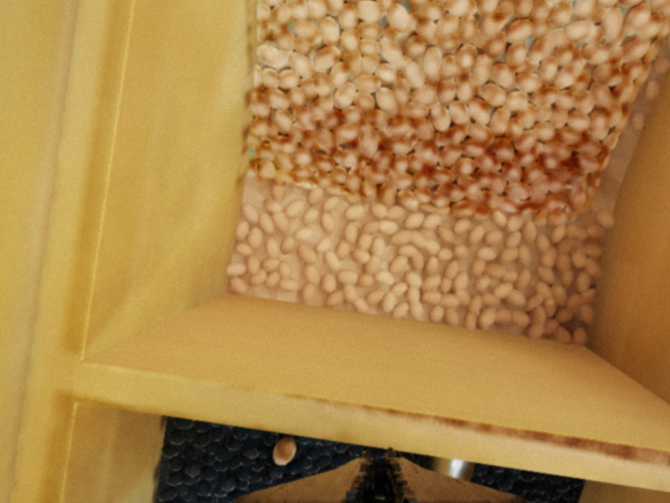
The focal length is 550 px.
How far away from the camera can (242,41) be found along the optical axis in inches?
11.98

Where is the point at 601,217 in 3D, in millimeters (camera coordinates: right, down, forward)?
(168, -22, 335)

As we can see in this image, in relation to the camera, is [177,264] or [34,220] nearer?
[34,220]

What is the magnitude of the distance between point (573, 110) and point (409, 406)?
0.22 m

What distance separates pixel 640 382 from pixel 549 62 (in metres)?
0.18

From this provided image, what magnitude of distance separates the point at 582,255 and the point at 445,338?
0.359 ft

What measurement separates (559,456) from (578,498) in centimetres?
16.2

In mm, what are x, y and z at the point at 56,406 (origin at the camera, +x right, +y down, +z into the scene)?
(-96, 54, 199)

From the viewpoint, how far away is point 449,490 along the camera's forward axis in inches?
3.90

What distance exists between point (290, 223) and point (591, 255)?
0.639 ft

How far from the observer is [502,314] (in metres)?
0.34

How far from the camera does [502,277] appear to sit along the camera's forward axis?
34.7cm

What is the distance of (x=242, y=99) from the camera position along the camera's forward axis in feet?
1.06

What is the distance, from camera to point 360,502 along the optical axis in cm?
10.3

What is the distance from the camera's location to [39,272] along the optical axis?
194 millimetres

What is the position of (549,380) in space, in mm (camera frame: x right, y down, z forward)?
(100, 60, 249)

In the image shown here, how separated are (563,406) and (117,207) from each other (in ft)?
0.61

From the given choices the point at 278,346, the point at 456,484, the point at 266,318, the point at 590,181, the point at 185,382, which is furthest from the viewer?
the point at 590,181

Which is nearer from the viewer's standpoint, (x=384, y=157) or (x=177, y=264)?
(x=177, y=264)

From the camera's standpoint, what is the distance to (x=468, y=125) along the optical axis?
0.33m

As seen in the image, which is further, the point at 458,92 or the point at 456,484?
the point at 458,92

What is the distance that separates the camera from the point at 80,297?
0.20 metres

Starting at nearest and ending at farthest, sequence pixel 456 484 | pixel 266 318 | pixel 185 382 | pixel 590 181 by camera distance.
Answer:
pixel 456 484 < pixel 185 382 < pixel 266 318 < pixel 590 181
